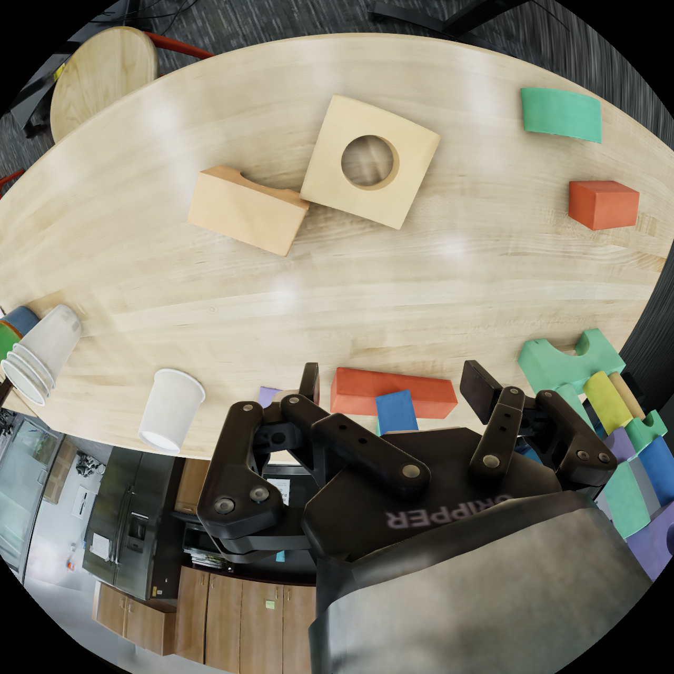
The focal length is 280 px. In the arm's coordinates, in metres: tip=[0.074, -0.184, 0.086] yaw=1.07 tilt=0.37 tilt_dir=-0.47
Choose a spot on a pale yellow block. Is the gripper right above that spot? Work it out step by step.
Pale yellow block: at (406, 168)
Going straight down, the gripper lands at: (372, 284)
Gap right in the picture ~ 0.014 m
Gap up in the picture ~ 0.105 m
Picture right, in the arm's axes = (cos(yaw), sin(yaw)) = (cos(1.07), sin(1.07)) = (0.480, 0.877)
Picture up, in the arm's axes = (-sin(yaw), cos(yaw)) = (-0.877, 0.480)
Move = gap right * picture right + gap up * picture up = 0.014 * (0.480, 0.877) + 0.105 * (-0.877, 0.480) = (-0.085, 0.063) m
New position = tip + move = (0.074, -0.184) + (-0.085, 0.063) = (-0.011, -0.121) m
Length of the move = sqrt((-0.085)**2 + 0.063**2) = 0.106 m
Lined up (within 0.02 m)? 0.106 >= 0.02, so no
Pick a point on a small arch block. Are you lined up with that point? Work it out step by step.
Small arch block: at (217, 199)
Going straight down, the gripper lands at: (372, 284)
Gap right in the picture ~ -0.108 m
Gap up in the picture ~ 0.091 m
Picture right, in the arm's axes = (cos(yaw), sin(yaw)) = (cos(1.07), sin(1.07)) = (0.480, 0.877)
Picture up, in the arm's axes = (-sin(yaw), cos(yaw)) = (-0.877, 0.480)
Move = gap right * picture right + gap up * picture up = -0.108 * (0.480, 0.877) + 0.091 * (-0.877, 0.480) = (-0.132, -0.051) m
New position = tip + move = (0.074, -0.184) + (-0.132, -0.051) = (-0.058, -0.235) m
Length of the move = sqrt((-0.132)**2 + (-0.051)**2) = 0.142 m
Lined up (within 0.02 m)? 0.142 >= 0.02, so no
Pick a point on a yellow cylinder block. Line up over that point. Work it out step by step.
Yellow cylinder block: at (601, 400)
Going straight down, the gripper lands at: (372, 284)
Gap right in the picture ~ 0.266 m
Gap up in the picture ~ -0.065 m
Picture right, in the arm's axes = (cos(yaw), sin(yaw)) = (cos(1.07), sin(1.07)) = (0.480, 0.877)
Picture up, in the arm's axes = (-sin(yaw), cos(yaw)) = (-0.877, 0.480)
Move = gap right * picture right + gap up * picture up = 0.266 * (0.480, 0.877) + (-0.065) * (-0.877, 0.480) = (0.185, 0.202) m
New position = tip + move = (0.074, -0.184) + (0.185, 0.202) = (0.259, 0.018) m
Length of the move = sqrt(0.185**2 + 0.202**2) = 0.274 m
Lined up before the move (within 0.02 m)? 0.274 >= 0.02, so no
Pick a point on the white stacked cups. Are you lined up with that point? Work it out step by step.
White stacked cups: at (46, 343)
Going straight down, the gripper lands at: (372, 284)
Gap right in the picture ~ -0.369 m
Gap up in the picture ~ -0.007 m
Picture right, in the arm's axes = (cos(yaw), sin(yaw)) = (cos(1.07), sin(1.07)) = (0.480, 0.877)
Picture up, in the arm's axes = (-sin(yaw), cos(yaw)) = (-0.877, 0.480)
Move = gap right * picture right + gap up * picture up = -0.369 * (0.480, 0.877) + (-0.007) * (-0.877, 0.480) = (-0.171, -0.327) m
New position = tip + move = (0.074, -0.184) + (-0.171, -0.327) = (-0.097, -0.511) m
Length of the move = sqrt((-0.171)**2 + (-0.327)**2) = 0.369 m
Lined up (within 0.02 m)? 0.369 >= 0.02, so no
